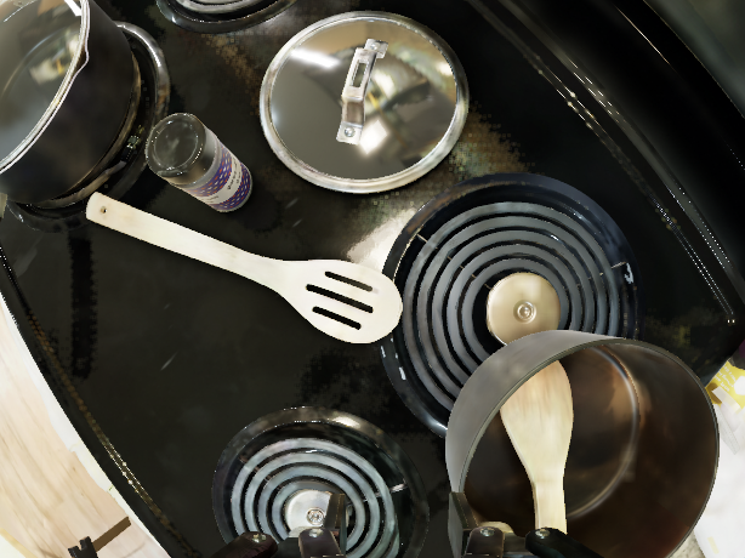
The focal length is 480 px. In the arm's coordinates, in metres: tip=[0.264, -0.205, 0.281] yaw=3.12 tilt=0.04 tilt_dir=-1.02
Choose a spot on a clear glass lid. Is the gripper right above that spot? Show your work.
Clear glass lid: at (27, 56)
Where the gripper would land: (395, 420)
Offset right in the image ≈ -0.291 m
Offset up in the image ≈ 0.279 m
Image right, in the arm's axes = (cos(yaw), sin(yaw)) = (cos(3.12), sin(3.12)) = (-1.000, 0.022)
Image up, in the arm's axes = (-sin(yaw), cos(yaw)) = (-0.022, -1.000)
Move = offset right × image right + offset up × image up = -0.291 × (-1.000, 0.022) + 0.279 × (-0.022, -1.000) = (0.285, -0.285) m
New position = tip + move = (0.264, -0.205) + (0.285, -0.285) = (0.549, -0.490) m
Distance to move = √(0.285² + (-0.285)²) = 0.403 m
Lined up (within 0.02 m)? 0.403 ≥ 0.02, so no
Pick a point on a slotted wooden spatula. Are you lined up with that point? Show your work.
Slotted wooden spatula: at (130, 217)
Where the gripper would land: (395, 420)
Offset right in the image ≈ -0.234 m
Offset up in the image ≈ 0.165 m
Image right, in the arm's axes = (cos(yaw), sin(yaw)) = (cos(3.12), sin(3.12)) = (-1.000, 0.022)
Image up, in the arm's axes = (-sin(yaw), cos(yaw)) = (-0.022, -1.000)
Move = offset right × image right + offset up × image up = -0.234 × (-1.000, 0.022) + 0.165 × (-0.022, -1.000) = (0.230, -0.170) m
New position = tip + move = (0.264, -0.205) + (0.230, -0.170) = (0.494, -0.375) m
Distance to move = √(0.230² + (-0.170)²) = 0.286 m
Lined up (within 0.02 m)? 0.286 ≥ 0.02, so no
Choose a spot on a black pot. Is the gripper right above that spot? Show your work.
Black pot: at (96, 101)
Where the gripper would land: (395, 420)
Offset right in the image ≈ -0.246 m
Offset up in the image ≈ 0.254 m
Image right, in the arm's axes = (cos(yaw), sin(yaw)) = (cos(3.12), sin(3.12)) = (-1.000, 0.022)
Image up, in the arm's axes = (-sin(yaw), cos(yaw)) = (-0.022, -1.000)
Move = offset right × image right + offset up × image up = -0.246 × (-1.000, 0.022) + 0.254 × (-0.022, -1.000) = (0.240, -0.259) m
New position = tip + move = (0.264, -0.205) + (0.240, -0.259) = (0.504, -0.464) m
Distance to move = √(0.240² + (-0.259)²) = 0.353 m
Lined up (within 0.02 m)? 0.353 ≥ 0.02, so no
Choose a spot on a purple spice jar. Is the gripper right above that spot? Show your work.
Purple spice jar: at (232, 187)
Where the gripper would land: (395, 420)
Offset right in the image ≈ -0.124 m
Offset up in the image ≈ 0.179 m
Image right, in the arm's axes = (cos(yaw), sin(yaw)) = (cos(3.12), sin(3.12)) = (-1.000, 0.022)
Image up, in the arm's axes = (-sin(yaw), cos(yaw)) = (-0.022, -1.000)
Move = offset right × image right + offset up × image up = -0.124 × (-1.000, 0.022) + 0.179 × (-0.022, -1.000) = (0.120, -0.182) m
New position = tip + move = (0.264, -0.205) + (0.120, -0.182) = (0.384, -0.387) m
Distance to move = √(0.120² + (-0.182)²) = 0.218 m
Lined up (within 0.02 m)? 0.218 ≥ 0.02, so no
